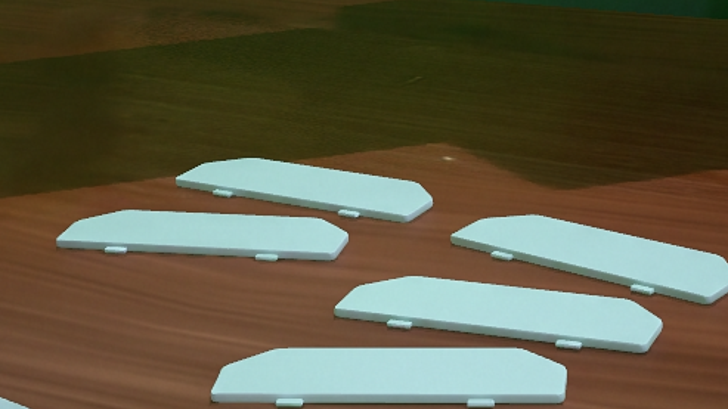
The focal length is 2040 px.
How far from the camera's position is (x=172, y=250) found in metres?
0.356

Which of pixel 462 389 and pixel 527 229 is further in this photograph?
pixel 527 229

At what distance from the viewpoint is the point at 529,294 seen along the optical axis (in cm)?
32.6

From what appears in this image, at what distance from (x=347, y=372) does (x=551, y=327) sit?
1.33 inches

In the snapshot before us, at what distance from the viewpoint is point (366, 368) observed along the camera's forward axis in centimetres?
30.4

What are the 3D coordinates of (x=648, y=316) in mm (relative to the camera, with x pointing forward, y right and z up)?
(315, 44, -17)

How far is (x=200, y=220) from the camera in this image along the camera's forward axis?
14.44 inches

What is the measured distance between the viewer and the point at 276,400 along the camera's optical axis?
0.297 meters

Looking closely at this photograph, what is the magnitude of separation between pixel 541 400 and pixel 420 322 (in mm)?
34

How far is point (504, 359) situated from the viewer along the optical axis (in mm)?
303

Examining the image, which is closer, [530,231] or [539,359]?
[539,359]

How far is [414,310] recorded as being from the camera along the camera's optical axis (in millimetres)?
323

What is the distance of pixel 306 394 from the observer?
297 millimetres

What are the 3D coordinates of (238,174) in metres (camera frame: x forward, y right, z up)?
(0.389, -0.024, 0.006)

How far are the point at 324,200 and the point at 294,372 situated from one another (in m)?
0.074

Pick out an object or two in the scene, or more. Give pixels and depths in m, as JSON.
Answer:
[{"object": "white battery cover", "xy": [309, 369], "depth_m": 0.304}]

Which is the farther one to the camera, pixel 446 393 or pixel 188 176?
pixel 188 176

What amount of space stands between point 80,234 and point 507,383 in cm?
10.1
